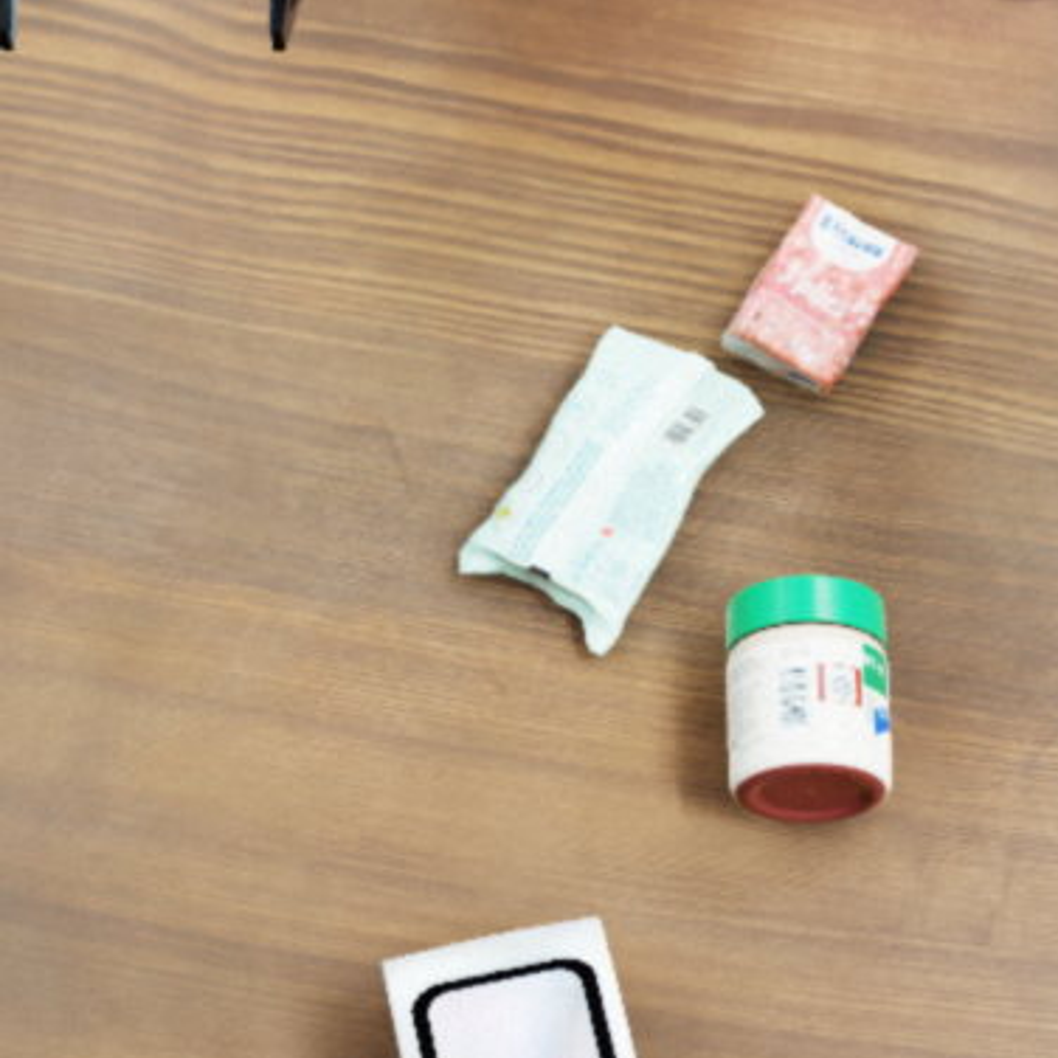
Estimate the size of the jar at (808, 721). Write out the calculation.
Physical span: about 8.4 cm
Endpoints: (805, 625), (812, 821)
Span in the image = sqrt((812 - 805)^2 + (821 - 625)^2) = 196 px
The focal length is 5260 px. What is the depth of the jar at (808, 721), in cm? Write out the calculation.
Distance = focal length * physical span / span in the image = 5260 * 8.4 / 196 = 225.4 cm
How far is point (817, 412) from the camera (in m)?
2.230
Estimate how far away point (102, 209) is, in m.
2.255
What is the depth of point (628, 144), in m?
2.276
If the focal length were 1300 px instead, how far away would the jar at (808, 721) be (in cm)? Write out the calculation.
Distance = focal length * physical span / span in the image = 1300 * 8.4 / 196 = 55.7 cm
